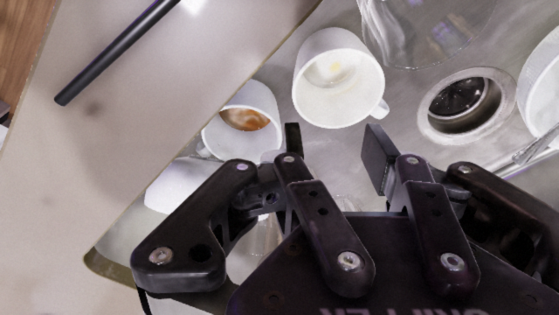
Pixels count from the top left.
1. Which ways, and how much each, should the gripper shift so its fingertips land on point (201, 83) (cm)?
7.1 to the left, then 2.5 up, then 2.1 forward
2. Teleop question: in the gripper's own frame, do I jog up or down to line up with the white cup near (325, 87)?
down
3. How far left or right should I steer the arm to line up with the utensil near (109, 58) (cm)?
11.5 to the left
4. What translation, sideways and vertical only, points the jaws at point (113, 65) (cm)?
11.8 to the left, then 3.5 up
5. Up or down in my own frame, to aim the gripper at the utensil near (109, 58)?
up
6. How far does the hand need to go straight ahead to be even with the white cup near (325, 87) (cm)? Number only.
21.1
